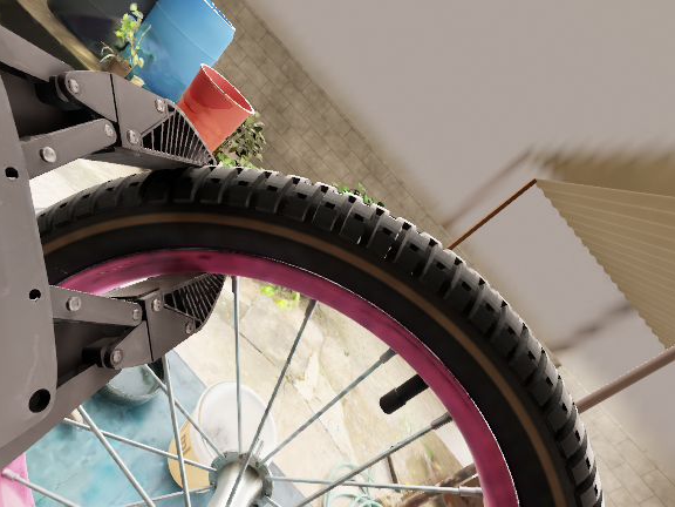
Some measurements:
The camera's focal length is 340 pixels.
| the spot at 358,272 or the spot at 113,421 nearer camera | the spot at 358,272 |
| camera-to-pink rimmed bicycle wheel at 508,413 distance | 0.148 m |
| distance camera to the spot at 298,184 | 0.154 m |
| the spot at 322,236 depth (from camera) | 0.146 m |
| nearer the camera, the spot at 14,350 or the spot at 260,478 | the spot at 14,350 |
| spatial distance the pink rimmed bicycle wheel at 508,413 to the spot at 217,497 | 0.171 m |
